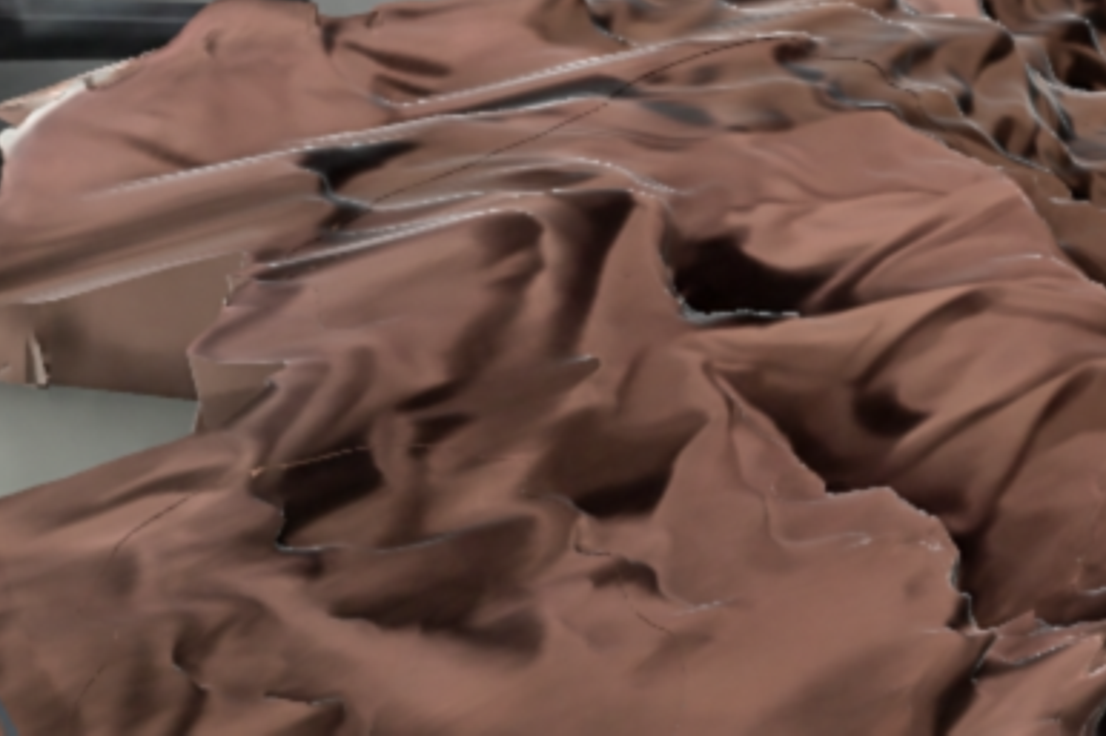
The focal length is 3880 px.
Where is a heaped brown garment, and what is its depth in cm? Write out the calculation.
Pixel: (640, 196)
Opposite edges: (318, 296), (925, 117)
Apparent size = √((925 - 318)² + (296 - 117)²) = 633 px
Actual size ≈ 22.0 cm
Depth = focal length × actual size / apparent size = 3880 × 22.0 / 633 = 134.8 cm
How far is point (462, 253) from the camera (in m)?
1.32
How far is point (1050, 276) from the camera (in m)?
1.31
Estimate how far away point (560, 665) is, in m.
1.25
